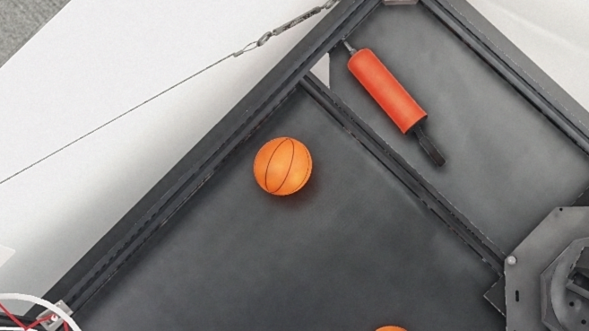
Q1. Set the gripper width for the basketball near x=285, y=177: how wide is it?
A1. 0.2 feet.

Q2. Q: distance between the basketball near x=285, y=177 and the ball pump near x=364, y=65?
A2. 0.5 feet.

